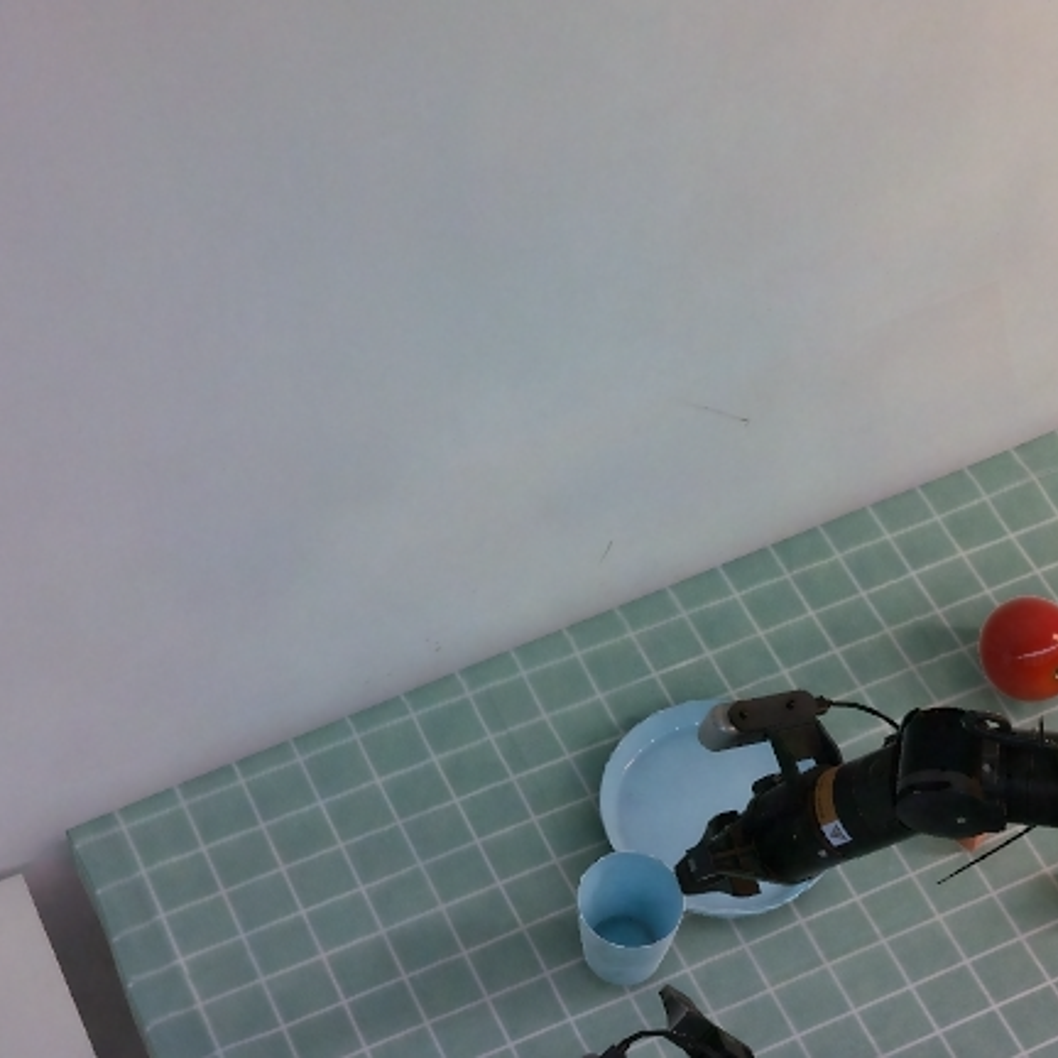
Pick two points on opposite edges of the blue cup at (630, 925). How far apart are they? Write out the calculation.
Actual span ~ 9.6 cm
Edges: (630, 850), (630, 983)
Apparent span = 983 - 850 = 133 px
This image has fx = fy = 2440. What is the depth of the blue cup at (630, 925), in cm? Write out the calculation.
Distance from the camera = focal length * actual span / apparent span = 2440 * 9.6 / 133 = 176.1 cm
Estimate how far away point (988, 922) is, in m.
1.78
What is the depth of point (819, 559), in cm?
196.8
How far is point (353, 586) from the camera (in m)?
1.73
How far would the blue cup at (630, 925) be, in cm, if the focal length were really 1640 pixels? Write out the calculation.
Distance from the camera = focal length * actual span / apparent span = 1640 * 9.6 / 133 = 118.4 cm
